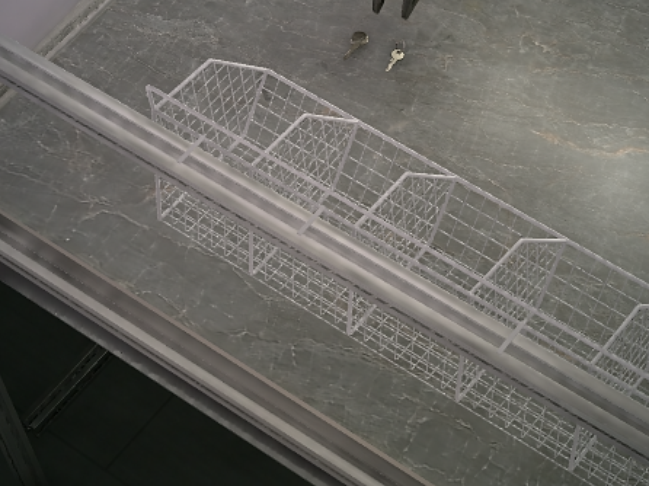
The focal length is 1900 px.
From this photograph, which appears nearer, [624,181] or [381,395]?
[381,395]

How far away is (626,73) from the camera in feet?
6.778

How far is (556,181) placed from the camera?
6.536ft

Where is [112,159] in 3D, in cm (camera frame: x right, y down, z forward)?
(-22.9, -9.1, 206.2)

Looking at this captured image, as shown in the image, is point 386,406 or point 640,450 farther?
point 386,406

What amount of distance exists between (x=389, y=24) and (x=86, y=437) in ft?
2.969

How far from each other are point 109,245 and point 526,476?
20.03 inches

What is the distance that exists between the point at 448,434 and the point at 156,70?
1.867 feet

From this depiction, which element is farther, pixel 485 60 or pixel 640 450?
pixel 485 60

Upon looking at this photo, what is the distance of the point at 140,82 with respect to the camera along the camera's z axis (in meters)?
2.121

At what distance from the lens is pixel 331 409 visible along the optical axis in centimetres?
186.0

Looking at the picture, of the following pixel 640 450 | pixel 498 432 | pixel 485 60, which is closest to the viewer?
pixel 640 450

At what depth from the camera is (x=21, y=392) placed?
2.798 m

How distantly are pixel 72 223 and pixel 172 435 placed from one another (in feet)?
2.549

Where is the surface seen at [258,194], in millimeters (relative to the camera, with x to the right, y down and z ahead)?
(-53, -39, 1530)

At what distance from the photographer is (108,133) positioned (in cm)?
158.2

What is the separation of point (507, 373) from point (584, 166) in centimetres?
61.2

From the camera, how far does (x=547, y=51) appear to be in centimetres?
209.3

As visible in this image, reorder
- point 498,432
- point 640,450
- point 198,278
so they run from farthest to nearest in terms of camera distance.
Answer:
1. point 198,278
2. point 498,432
3. point 640,450

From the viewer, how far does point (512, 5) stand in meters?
2.136

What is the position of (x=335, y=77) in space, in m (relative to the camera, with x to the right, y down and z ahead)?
(0.012, -0.182, 2.099)

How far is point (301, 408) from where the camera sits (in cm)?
188.0

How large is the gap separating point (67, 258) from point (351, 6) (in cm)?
44.0
